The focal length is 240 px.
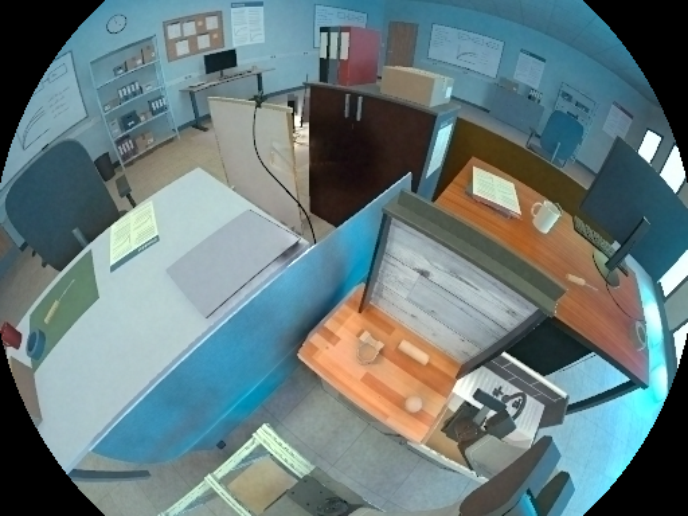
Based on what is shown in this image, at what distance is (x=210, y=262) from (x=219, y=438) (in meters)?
0.831

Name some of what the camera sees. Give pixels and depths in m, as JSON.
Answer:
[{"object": "pale wooden cylinder", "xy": [419, 356], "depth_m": 0.569}, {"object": "thin grey slab", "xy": [211, 266], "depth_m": 0.533}]

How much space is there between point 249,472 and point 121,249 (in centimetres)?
91.2

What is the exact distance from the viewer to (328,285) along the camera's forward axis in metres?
0.714

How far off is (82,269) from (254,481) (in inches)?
38.95

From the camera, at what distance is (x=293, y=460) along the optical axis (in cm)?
37.2

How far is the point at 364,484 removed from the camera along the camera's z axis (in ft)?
2.338

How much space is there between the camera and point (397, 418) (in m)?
0.490

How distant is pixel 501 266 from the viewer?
0.333 m

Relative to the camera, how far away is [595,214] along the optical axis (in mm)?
561

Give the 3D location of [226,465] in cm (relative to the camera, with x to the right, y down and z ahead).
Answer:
(-26.5, 46.7, 35.7)

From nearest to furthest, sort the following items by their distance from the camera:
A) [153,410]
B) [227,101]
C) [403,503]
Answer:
[153,410] → [403,503] → [227,101]

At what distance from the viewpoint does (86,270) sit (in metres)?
0.495

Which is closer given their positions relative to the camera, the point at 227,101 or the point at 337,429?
the point at 337,429

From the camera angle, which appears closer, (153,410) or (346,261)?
(153,410)

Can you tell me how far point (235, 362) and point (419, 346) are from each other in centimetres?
48.1

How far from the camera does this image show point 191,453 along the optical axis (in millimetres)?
707

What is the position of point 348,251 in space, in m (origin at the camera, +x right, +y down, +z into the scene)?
(0.014, -0.018, 0.721)
